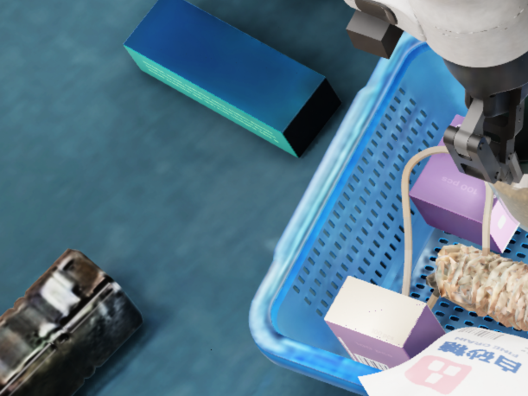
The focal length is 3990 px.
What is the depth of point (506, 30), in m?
2.44
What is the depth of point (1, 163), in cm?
293.9
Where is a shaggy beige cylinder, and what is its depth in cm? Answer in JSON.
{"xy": [477, 282], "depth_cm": 271.6}
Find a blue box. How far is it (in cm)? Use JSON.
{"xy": [194, 55], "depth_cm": 289.2}
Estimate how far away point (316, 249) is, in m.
2.72
